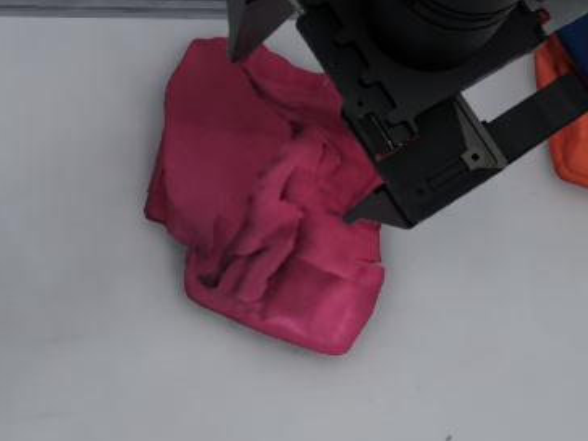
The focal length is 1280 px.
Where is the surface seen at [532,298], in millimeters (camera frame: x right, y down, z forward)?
(150, 49, 811)

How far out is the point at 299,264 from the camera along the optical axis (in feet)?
2.37

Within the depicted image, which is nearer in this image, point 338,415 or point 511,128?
point 511,128

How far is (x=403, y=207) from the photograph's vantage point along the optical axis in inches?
21.44

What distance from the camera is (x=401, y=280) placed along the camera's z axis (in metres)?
0.78

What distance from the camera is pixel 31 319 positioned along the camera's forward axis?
2.220ft

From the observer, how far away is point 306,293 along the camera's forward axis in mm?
720

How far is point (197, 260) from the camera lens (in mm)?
702

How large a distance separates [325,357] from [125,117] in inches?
7.30

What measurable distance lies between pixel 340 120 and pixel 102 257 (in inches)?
6.78

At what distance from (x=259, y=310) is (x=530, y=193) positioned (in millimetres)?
236

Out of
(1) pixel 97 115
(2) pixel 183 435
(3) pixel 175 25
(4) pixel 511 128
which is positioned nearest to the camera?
(4) pixel 511 128

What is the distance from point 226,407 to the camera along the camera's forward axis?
69.4 cm

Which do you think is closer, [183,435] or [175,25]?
[183,435]

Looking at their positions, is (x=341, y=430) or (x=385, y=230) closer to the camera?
(x=341, y=430)

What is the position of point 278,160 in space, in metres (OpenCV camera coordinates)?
(-0.009, -0.034, 0.732)

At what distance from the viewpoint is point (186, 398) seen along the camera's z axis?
0.69 m

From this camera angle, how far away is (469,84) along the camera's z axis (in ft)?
1.78

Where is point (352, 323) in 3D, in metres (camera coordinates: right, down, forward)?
(0.033, 0.058, 0.719)

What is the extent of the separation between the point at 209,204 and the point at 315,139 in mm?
82

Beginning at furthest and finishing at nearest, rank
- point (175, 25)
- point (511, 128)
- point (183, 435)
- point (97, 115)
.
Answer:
point (175, 25), point (97, 115), point (183, 435), point (511, 128)

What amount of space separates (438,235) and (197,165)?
0.17m

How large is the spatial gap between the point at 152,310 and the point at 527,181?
11.36 inches
